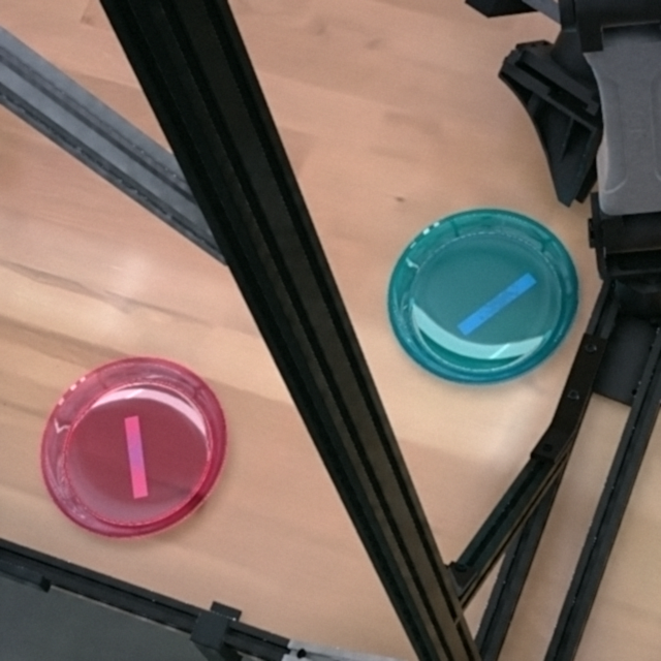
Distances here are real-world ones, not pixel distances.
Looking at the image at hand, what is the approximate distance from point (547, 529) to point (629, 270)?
212mm

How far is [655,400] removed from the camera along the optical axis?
170.7 cm

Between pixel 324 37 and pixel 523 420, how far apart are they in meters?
0.40

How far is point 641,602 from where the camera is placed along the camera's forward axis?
1667 millimetres

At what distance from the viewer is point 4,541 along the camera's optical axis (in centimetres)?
175.4

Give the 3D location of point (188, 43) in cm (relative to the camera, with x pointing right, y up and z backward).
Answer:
(-5.0, 10.0, -75.8)

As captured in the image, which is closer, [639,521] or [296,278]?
[296,278]

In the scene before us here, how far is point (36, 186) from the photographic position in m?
1.90

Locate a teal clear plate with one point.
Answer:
(511,313)

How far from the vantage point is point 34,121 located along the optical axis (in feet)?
2.87

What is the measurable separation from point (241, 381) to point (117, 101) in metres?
0.30

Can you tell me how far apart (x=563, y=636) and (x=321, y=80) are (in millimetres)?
543

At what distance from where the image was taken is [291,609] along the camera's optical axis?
1.71 m

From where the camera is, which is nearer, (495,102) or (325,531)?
(325,531)

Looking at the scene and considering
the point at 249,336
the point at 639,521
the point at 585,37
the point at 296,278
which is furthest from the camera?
the point at 249,336

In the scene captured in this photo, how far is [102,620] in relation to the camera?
261.9 centimetres

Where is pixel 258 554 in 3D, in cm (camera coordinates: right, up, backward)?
(-5.7, -17.9, -173.5)

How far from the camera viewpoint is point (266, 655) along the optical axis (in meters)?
1.68

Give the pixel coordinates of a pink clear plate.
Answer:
(169, 440)
